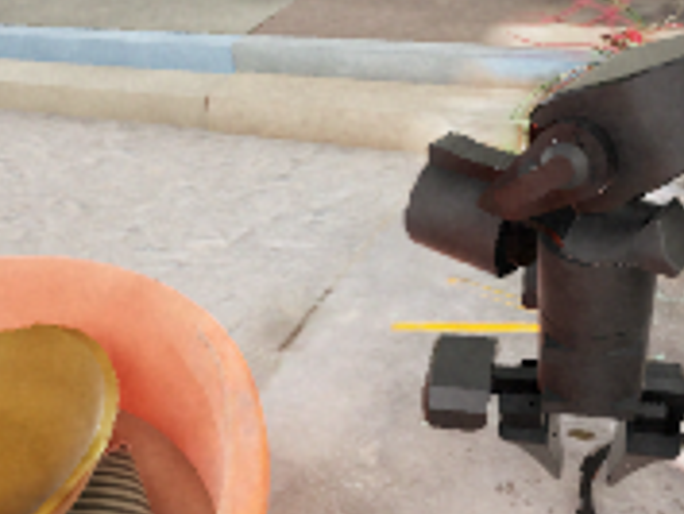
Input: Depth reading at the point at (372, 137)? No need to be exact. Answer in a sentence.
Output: The range from the camera to the point at (372, 137) is 1.00 m.
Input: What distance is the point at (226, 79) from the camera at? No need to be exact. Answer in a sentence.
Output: The camera is separated from the point at (226, 79) by 1.13 m.
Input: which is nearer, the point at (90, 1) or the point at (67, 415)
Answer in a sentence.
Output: Comparing how far the point at (90, 1) and the point at (67, 415) are from the camera, the nearer is the point at (67, 415).
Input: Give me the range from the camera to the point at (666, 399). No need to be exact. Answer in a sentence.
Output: The camera is separated from the point at (666, 399) by 0.45 m.
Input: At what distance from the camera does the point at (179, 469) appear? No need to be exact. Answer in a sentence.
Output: Relative to the camera, the point at (179, 469) sits at a depth of 0.52 m.
